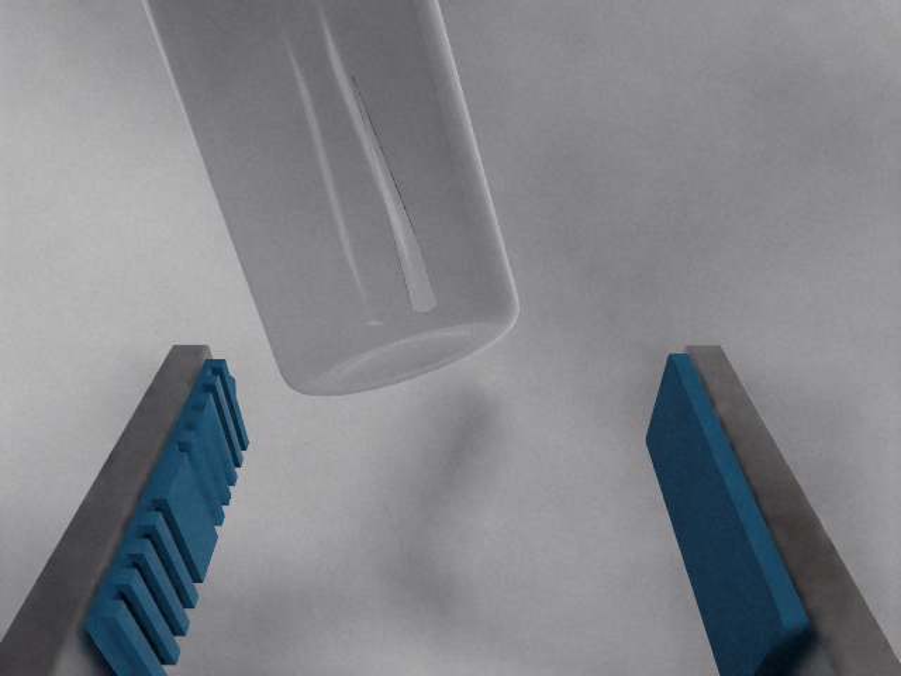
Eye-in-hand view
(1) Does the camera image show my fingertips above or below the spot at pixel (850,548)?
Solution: above
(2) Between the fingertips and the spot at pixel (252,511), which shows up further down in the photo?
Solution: the spot at pixel (252,511)
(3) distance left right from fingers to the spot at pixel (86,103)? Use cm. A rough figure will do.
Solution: 11 cm to the left
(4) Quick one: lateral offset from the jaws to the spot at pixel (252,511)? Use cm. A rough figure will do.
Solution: 7 cm to the left
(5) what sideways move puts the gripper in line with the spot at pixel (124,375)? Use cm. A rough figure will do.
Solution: 11 cm to the left
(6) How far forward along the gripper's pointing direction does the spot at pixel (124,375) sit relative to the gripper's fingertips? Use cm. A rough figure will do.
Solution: 8 cm
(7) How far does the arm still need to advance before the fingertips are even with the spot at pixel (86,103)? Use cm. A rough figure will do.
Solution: 12 cm
